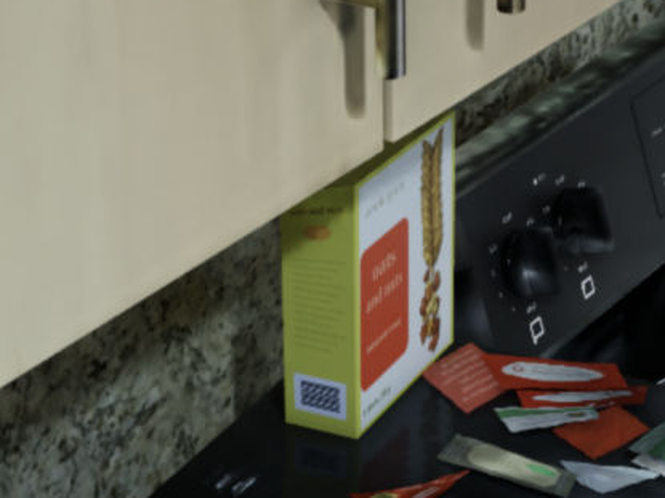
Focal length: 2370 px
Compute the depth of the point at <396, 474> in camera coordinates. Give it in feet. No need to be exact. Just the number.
4

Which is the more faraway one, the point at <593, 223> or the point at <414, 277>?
point at <593, 223>

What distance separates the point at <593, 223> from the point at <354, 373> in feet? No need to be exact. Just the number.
1

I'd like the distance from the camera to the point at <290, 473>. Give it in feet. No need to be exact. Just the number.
4

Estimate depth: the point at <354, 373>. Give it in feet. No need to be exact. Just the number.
4

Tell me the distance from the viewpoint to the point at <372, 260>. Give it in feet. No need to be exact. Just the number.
4

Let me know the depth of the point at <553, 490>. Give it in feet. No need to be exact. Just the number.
4

